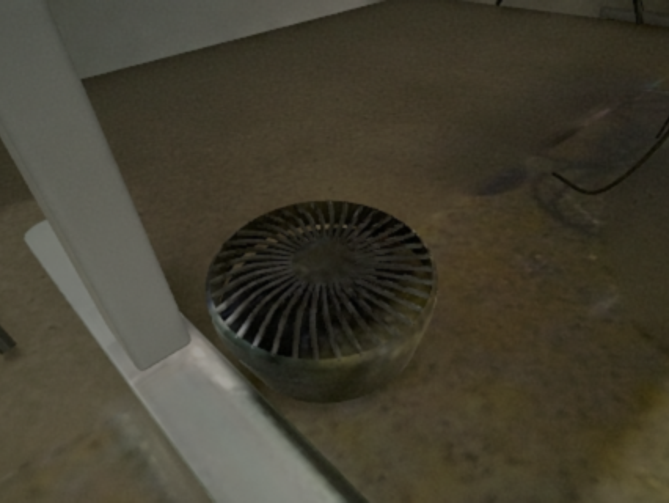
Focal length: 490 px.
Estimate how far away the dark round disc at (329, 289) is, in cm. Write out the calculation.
Actual span ≈ 20.0 cm
Endpoints: (249, 370), (399, 220)
Apparent span = √((399 − 249)² + (370 − 220)²) = 212 px
Distance from the camera = focal length × actual span ÷ apparent span = 490 × 20.0 ÷ 212 = 46.2 cm
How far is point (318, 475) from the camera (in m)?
0.340
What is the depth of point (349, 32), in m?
1.458
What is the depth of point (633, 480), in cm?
35.9
